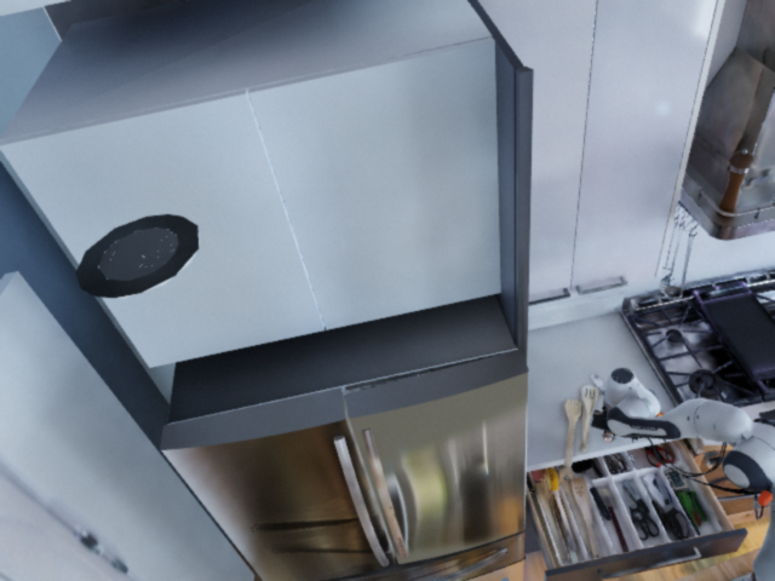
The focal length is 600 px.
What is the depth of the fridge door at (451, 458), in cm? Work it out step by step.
Real size ~ 45.4 cm
Opposite edges: (368, 476), (526, 442)
Apparent size = sqrt((526 - 368)**2 + (476 - 442)**2) = 162 px
Depth = focal length * real size / apparent size = 600 * 45.4 / 162 = 168.1 cm
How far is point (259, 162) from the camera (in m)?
1.222
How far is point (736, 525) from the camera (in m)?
2.799
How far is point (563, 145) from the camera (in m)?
1.665
